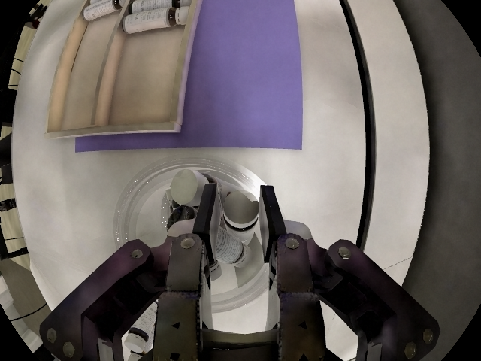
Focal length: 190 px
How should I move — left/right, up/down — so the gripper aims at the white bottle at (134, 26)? 11.4 cm to the left and 13.8 cm up
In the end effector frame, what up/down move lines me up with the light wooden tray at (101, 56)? 11.6 cm up
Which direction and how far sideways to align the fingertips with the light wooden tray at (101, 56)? 16.9 cm to the left
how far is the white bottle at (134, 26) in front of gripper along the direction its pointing 11.3 cm
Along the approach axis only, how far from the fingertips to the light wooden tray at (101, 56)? 11.9 cm
